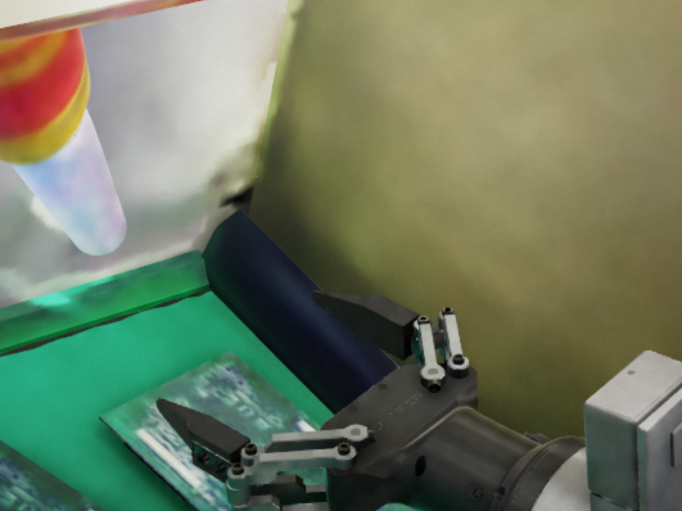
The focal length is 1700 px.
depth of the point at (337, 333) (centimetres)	97.4
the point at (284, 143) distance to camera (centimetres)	100.7
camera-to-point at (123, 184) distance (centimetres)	96.0
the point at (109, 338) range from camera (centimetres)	96.0
